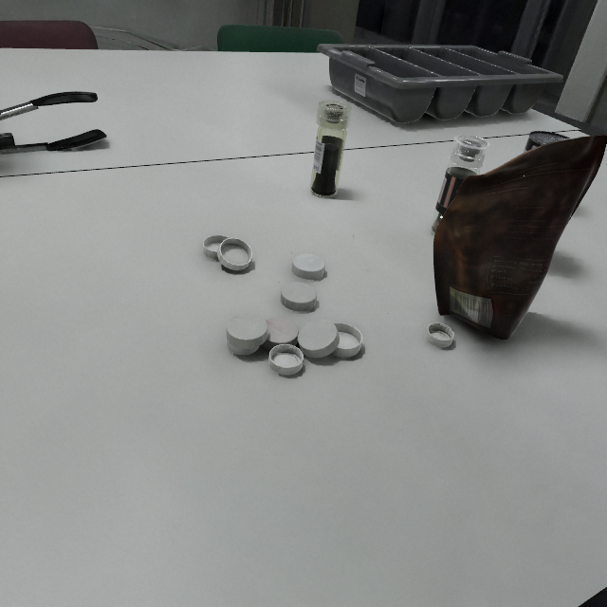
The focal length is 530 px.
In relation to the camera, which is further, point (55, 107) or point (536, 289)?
point (55, 107)

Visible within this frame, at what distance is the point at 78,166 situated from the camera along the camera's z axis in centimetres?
78.3

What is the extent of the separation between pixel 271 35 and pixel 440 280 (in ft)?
4.872

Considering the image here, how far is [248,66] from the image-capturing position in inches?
55.02

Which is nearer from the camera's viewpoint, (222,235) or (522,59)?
(222,235)

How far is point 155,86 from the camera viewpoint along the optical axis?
3.785 ft

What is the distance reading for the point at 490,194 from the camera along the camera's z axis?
47.0 centimetres

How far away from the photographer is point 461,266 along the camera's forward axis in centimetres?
53.5

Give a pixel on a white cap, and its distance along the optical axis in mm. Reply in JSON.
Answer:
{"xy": [299, 266], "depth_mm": 611}

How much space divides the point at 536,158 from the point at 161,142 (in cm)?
63.7

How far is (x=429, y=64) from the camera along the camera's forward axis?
50.73 inches

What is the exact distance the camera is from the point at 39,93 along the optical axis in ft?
3.369

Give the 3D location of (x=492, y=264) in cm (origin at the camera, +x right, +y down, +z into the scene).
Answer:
(19.2, -4.0, 53.3)

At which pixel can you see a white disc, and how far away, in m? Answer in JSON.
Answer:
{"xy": [251, 328], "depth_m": 0.492}

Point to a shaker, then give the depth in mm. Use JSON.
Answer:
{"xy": [326, 139], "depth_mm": 743}

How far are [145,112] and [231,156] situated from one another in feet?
0.837

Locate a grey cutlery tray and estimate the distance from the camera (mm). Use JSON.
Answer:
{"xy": [362, 70], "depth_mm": 1114}

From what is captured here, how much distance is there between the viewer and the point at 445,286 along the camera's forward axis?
565mm

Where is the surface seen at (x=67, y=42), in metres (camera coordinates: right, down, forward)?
(-0.649, -0.720, 1.447)

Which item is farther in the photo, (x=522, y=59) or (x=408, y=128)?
(x=522, y=59)

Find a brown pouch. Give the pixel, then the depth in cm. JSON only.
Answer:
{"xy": [502, 257], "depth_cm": 52.9}

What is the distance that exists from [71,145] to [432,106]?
0.760 meters
